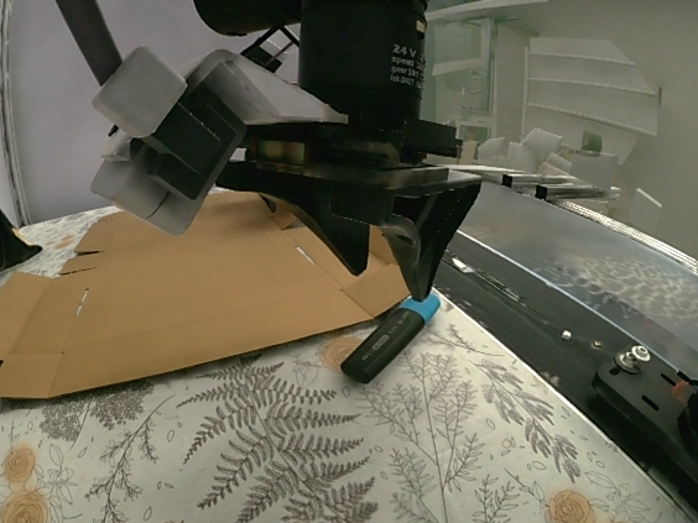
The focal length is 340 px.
### distance camera the spot at 245,323
Answer in centimeters. Tell me briefly.
It's 25.5 cm away.

### Next, the distance between the spot at 350,144 and the spot at 177,331. Answer in centimeters. Tell me briefly.
roughly 21.5 cm

### quick q: the spot at 663,372 under 40 cm from the cam? Return a boolean.
True

### how about the spot at 350,144, is it farther than 5 cm from the camera
Return a boolean.
True

### What's the distance from my viewpoint to the spot at 140,4, in centimeters? Tell me briefly.
It's roughly 53.9 cm from the lens.

